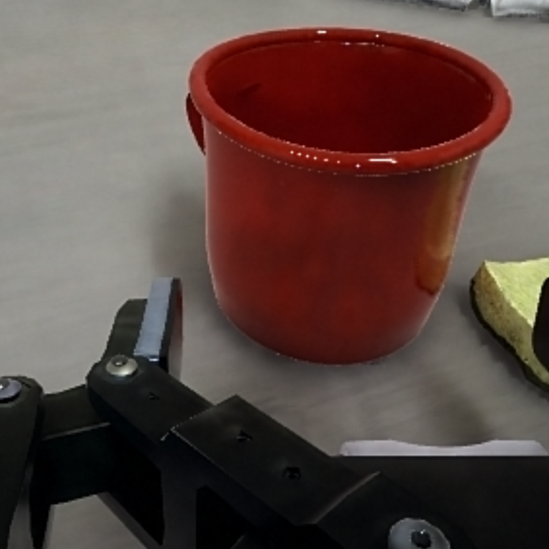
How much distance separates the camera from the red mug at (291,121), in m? 0.235
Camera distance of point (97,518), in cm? 16.9
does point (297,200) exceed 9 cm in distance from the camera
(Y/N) Y
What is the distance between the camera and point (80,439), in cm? 10.5
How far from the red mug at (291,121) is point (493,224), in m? 0.100
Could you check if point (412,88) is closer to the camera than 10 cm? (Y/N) N
